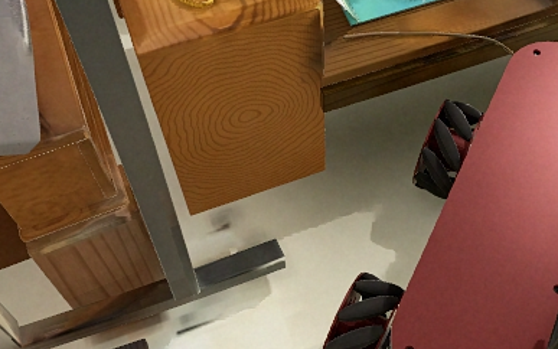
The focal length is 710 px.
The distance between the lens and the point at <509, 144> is ninety-nine centimetres.
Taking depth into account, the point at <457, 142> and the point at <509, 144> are twenty-five centimetres apart.
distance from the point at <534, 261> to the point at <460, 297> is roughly eleven centimetres
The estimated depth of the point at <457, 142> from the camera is one hundred twenty-four centimetres.
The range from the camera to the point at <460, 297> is eighty-eight centimetres.
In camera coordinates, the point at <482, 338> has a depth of eighty-five centimetres.
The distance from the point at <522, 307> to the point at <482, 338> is seven centimetres.
